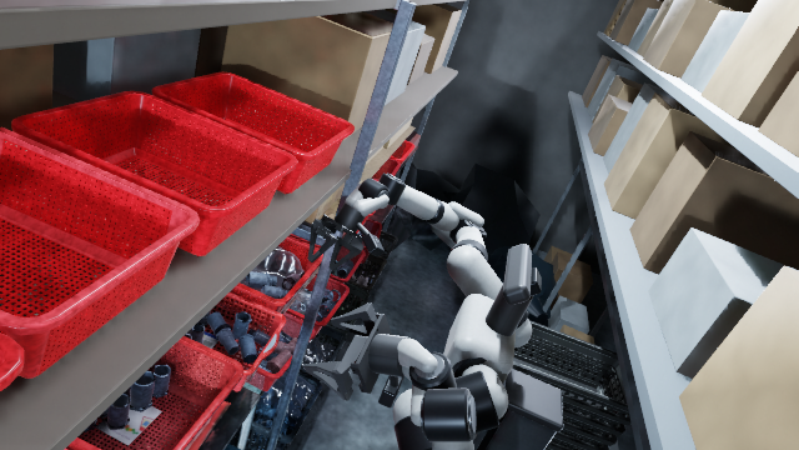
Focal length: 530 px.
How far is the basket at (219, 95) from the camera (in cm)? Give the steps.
Physical size ≈ 34.0 cm
Opposite edges: (207, 75), (326, 166)
Size in the image = √((326 − 207)² + (166 − 75)²) = 150 px
Distance = focal length × physical size ÷ size in the image = 530 × 34.0 ÷ 150 = 120.1 cm
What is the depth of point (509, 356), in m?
0.960
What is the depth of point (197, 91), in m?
1.153
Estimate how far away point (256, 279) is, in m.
1.302
